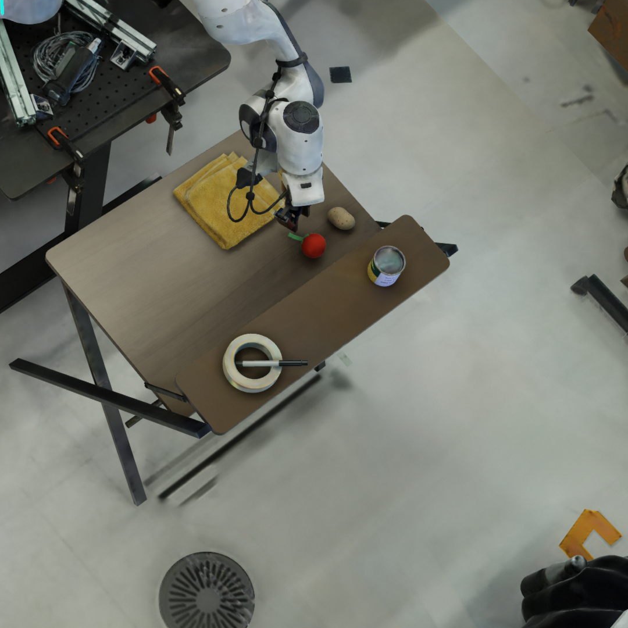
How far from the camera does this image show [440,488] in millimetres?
3623

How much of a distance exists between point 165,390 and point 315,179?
50.1cm

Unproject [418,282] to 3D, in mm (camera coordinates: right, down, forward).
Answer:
(214, -65, 2894)

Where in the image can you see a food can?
[378, 271]

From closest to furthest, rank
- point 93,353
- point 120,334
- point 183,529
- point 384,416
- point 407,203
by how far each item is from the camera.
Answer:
1. point 120,334
2. point 93,353
3. point 183,529
4. point 384,416
5. point 407,203

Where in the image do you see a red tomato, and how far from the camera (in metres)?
[316,241], 2.969 metres

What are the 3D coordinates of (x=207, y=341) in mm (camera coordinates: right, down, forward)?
(-217, 55, 2882)

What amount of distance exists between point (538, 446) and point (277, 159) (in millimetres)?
1348

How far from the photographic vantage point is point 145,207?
117.08 inches

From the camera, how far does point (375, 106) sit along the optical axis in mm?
4045

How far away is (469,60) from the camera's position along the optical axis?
417.7 centimetres

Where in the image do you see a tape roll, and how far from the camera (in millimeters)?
(238,341), 2727 millimeters

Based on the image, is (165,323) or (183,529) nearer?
(165,323)

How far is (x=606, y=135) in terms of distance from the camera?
4.173 m

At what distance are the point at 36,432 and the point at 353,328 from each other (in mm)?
1027

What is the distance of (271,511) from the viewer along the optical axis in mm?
3508

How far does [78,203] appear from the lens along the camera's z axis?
3.343 m

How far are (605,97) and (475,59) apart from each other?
1.339 ft

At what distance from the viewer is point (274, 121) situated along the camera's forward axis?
2660 mm

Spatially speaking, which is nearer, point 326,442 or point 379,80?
point 326,442
